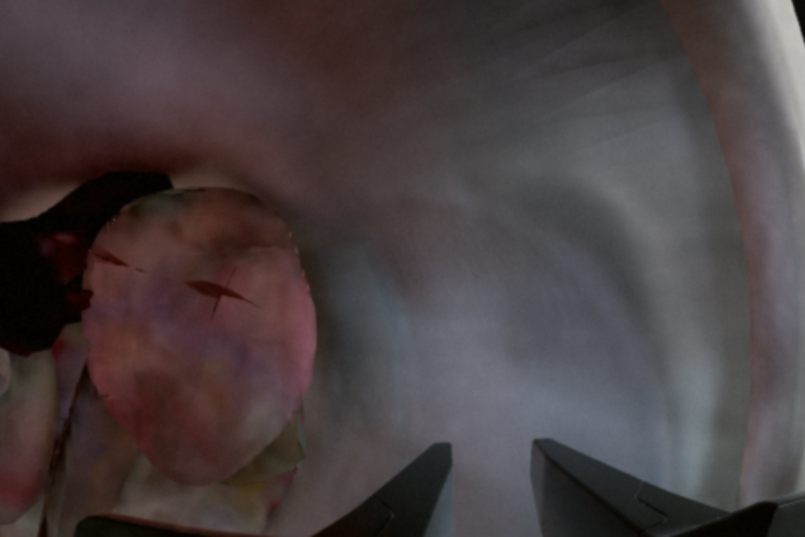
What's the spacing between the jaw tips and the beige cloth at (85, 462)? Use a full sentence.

Right now, the beige cloth at (85, 462) is 16.7cm from the gripper tips.

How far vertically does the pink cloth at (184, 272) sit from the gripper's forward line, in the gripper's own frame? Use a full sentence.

Aligning the fingers with the pink cloth at (184, 272), as seen in the wrist camera, takes a vertical move of 4.2cm up.

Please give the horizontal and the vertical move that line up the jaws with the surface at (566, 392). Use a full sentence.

The sideways and vertical offset from the gripper's axis to the surface at (566, 392) is 2.2cm right and 0.9cm up.

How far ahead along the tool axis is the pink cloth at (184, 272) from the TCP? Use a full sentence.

For the fingertips to be even with the pink cloth at (184, 272), the arm must advance 5.3cm.

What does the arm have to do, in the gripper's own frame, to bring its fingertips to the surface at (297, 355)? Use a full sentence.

In the gripper's frame, the offset from the fingertips to the surface at (297, 355) is 6.4cm left, 1.0cm up and 6.0cm forward.

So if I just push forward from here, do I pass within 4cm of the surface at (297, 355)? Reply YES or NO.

NO

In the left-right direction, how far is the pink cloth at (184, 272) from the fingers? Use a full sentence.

The lateral move that lines the hand up with the pink cloth at (184, 272) is 10.4cm left.

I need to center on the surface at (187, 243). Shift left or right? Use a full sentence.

In the photo, the surface at (187, 243) is found to the left of the gripper.

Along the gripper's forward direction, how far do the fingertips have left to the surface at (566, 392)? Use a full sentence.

Along the gripper's pointing direction, the surface at (566, 392) lies ahead of the fingertips by 2.1cm.

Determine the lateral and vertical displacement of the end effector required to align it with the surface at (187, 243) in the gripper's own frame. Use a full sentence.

In the gripper's own frame, pointing the fingers straight at the surface at (187, 243) calls for a shift of 10.6cm left and 5.2cm up.

